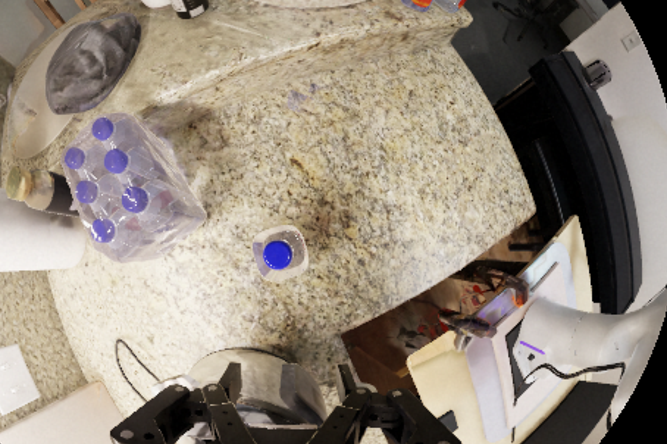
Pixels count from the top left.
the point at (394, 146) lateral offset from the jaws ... right 18.7 centimeters
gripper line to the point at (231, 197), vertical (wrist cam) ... up 17.2 centimeters
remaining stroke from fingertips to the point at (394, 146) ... 27.3 centimeters
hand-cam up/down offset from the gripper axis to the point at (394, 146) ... up 27.2 centimeters
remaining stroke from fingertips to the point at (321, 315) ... 27.0 centimeters
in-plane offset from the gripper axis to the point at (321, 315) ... right 4.4 centimeters, down 3.2 centimeters
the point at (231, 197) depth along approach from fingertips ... 26.7 centimeters
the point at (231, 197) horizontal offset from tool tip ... left 11.2 centimeters
